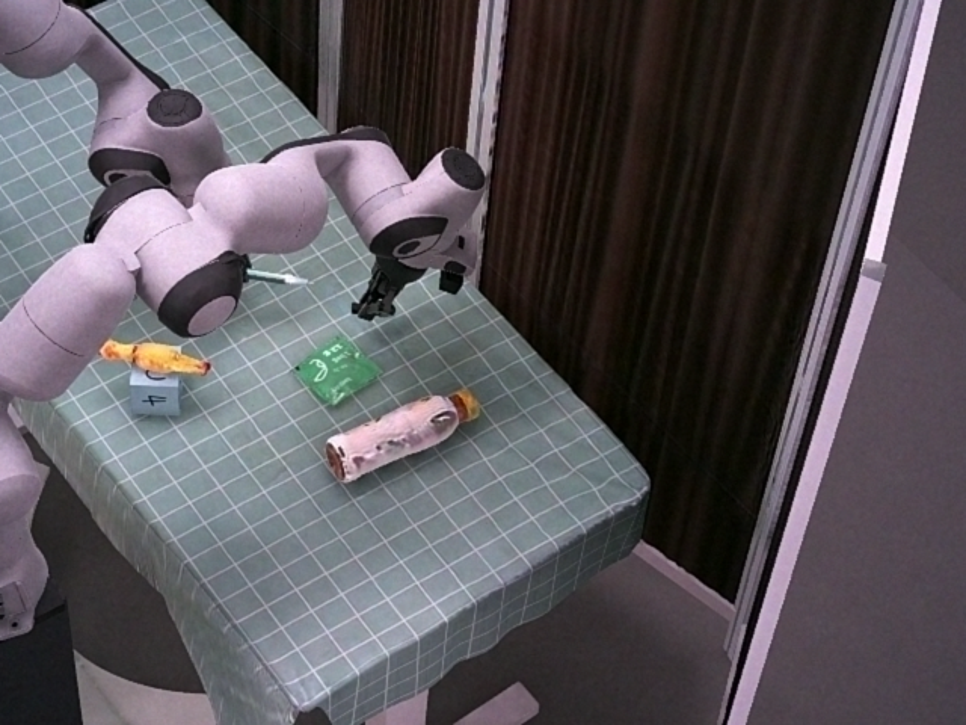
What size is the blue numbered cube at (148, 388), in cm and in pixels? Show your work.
Real size ≈ 6.9 cm
Opposite edges: (130, 387), (180, 391)
Apparent size = √((180 − 130)² + (391 − 387)²) = 50 px
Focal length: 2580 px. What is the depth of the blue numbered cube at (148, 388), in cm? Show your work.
Distance = focal length × real size ÷ apparent size = 2580 × 6.9 ÷ 50 = 356.0 cm
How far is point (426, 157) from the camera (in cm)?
410.5
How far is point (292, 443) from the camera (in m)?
3.56
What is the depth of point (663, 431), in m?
4.00
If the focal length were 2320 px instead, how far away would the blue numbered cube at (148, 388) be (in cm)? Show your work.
Distance = focal length × real size ÷ apparent size = 2320 × 6.9 ÷ 50 = 320.2 cm
